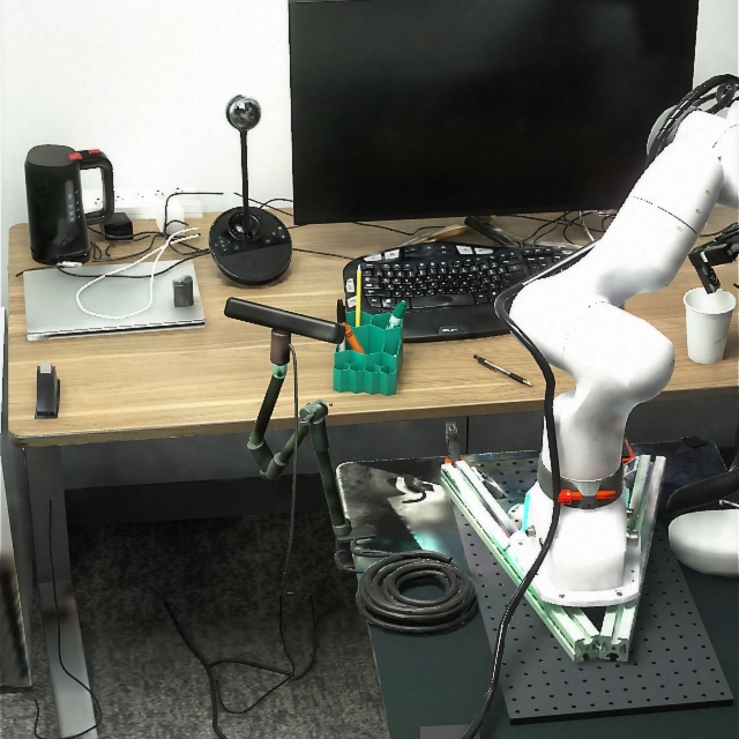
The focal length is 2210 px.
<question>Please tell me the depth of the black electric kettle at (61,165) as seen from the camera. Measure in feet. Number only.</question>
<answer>12.9</answer>
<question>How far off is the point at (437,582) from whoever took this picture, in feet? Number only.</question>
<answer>10.5</answer>
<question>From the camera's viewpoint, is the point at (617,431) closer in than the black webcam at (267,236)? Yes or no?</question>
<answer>yes</answer>
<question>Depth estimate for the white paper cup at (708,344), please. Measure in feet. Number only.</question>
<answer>12.1</answer>
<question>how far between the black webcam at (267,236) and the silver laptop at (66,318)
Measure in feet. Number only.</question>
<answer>1.3</answer>
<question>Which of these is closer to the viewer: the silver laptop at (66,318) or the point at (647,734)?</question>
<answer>point at (647,734)</answer>
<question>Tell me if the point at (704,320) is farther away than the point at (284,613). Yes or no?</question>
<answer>no</answer>
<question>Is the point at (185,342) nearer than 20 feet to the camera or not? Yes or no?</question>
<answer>yes</answer>
